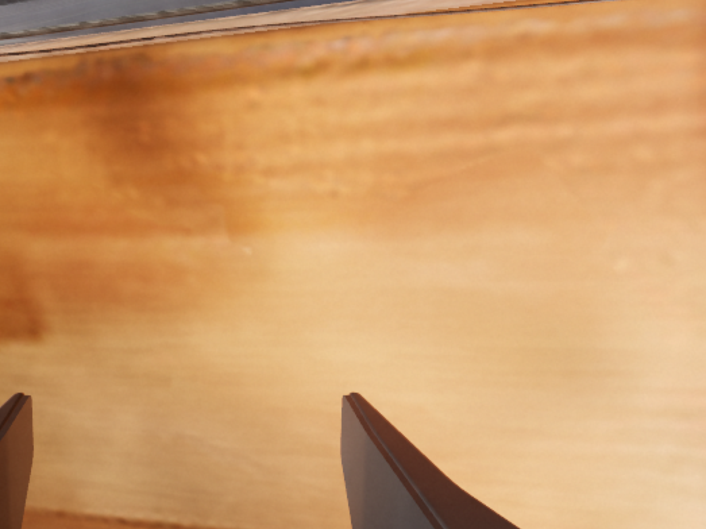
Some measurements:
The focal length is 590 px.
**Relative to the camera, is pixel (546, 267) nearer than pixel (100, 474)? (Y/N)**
Y

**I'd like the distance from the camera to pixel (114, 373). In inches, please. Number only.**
5.5

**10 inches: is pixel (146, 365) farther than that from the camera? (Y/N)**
N

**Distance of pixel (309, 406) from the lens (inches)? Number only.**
5.7

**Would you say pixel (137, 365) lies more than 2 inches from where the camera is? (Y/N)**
Y

